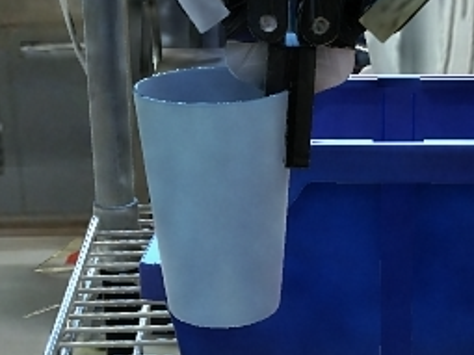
how wide would u say the light blue cup is
Report lengths in centimetres. Just the number.
4.2

How far does the light blue cup extend at its longest in centimetres? Just the number.
8.4

